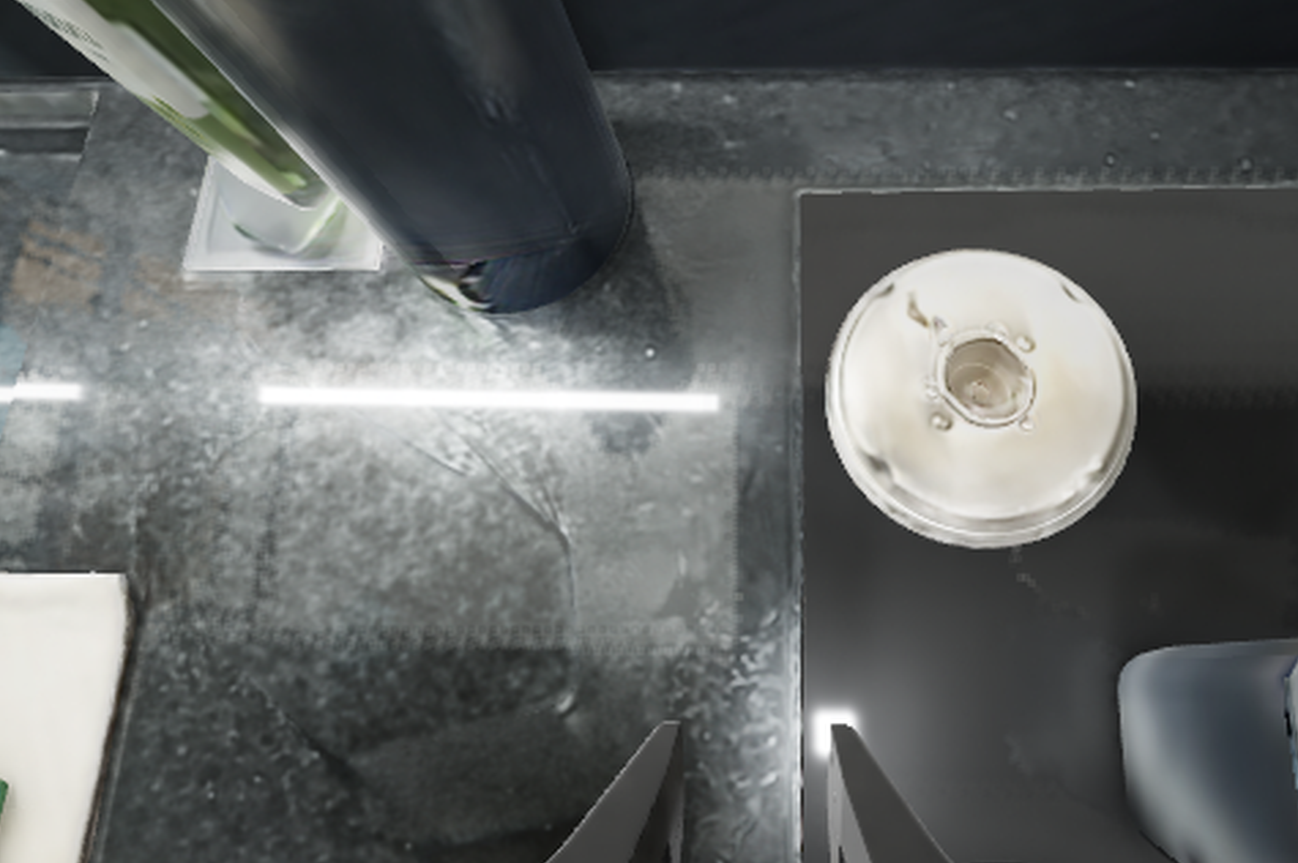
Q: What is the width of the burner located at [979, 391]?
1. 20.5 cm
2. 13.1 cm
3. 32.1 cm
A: 2.
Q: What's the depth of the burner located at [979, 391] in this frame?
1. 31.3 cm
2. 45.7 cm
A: 1.
